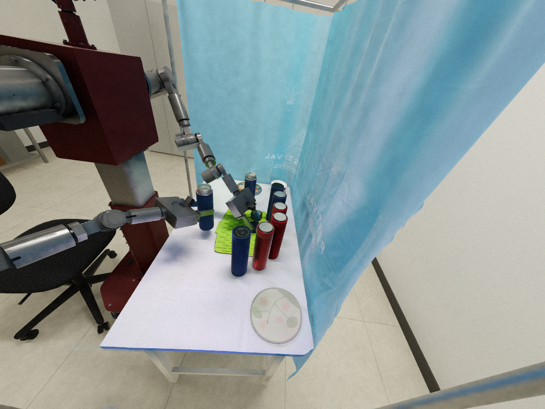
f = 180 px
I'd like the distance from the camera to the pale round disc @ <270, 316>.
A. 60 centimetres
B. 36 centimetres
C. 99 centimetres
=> A.
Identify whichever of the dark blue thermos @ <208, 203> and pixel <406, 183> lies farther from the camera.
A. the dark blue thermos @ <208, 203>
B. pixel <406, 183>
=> A.
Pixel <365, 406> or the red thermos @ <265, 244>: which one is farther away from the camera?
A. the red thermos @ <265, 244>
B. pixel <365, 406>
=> B.
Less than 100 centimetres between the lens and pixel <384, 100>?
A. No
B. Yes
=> B.
